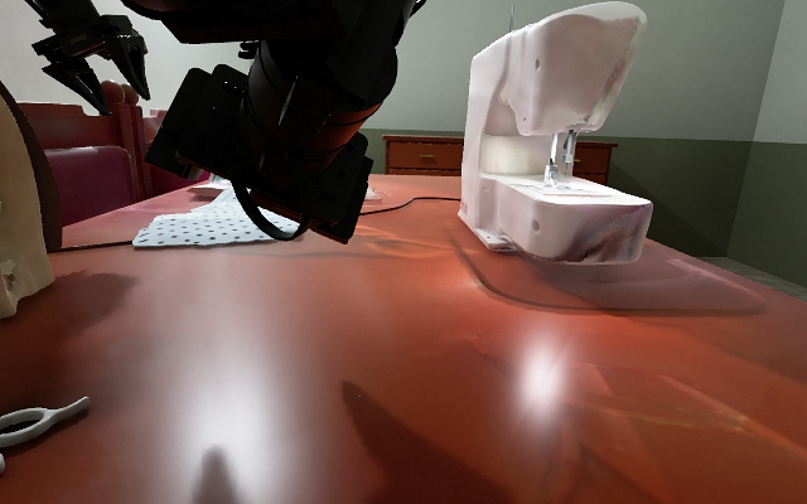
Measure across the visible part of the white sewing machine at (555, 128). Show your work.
Actual size: about 25.7 cm
Edge pixels: (555, 14), (555, 263)
Size in pixels = 263 - 14 = 249 px
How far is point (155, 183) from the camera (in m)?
1.070
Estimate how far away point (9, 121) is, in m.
0.383
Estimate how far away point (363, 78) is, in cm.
19.0
